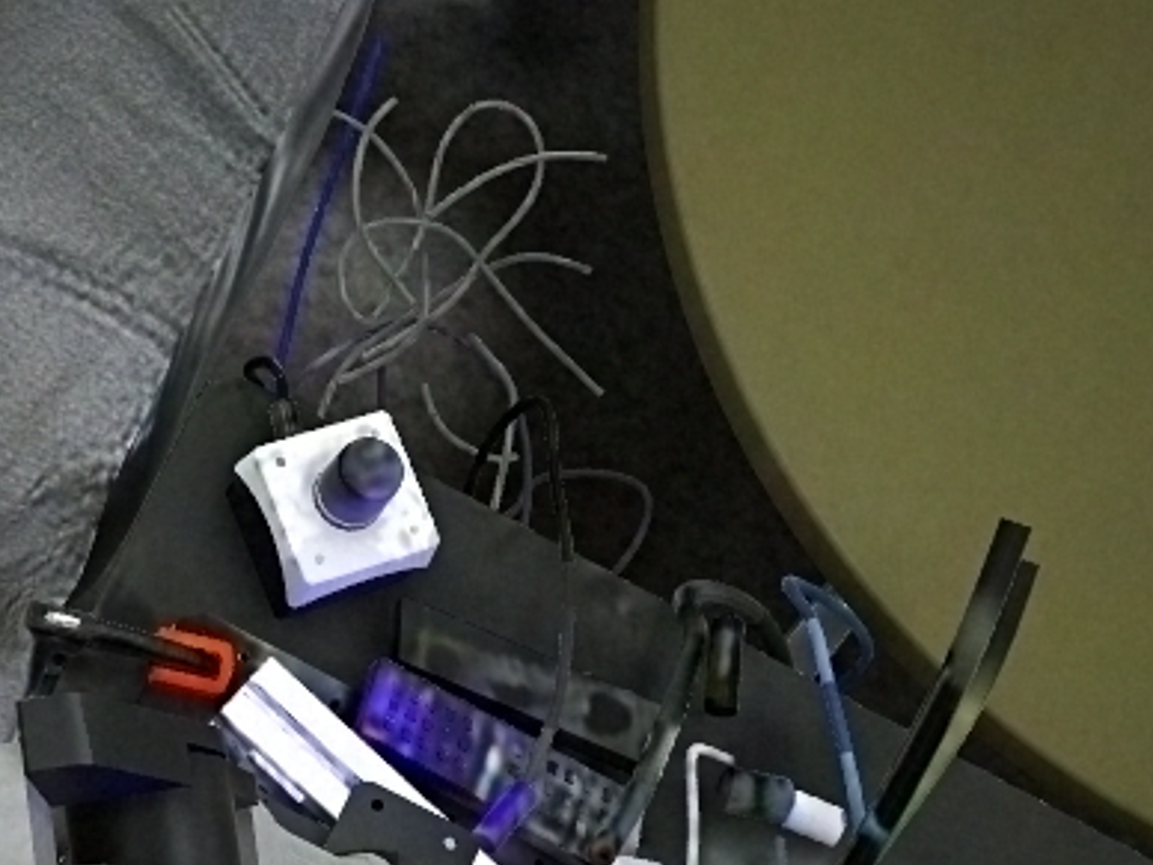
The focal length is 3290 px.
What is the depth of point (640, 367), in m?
2.594
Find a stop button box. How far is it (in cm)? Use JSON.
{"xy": [378, 527], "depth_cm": 162.0}
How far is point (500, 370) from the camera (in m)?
2.511
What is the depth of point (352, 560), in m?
1.611
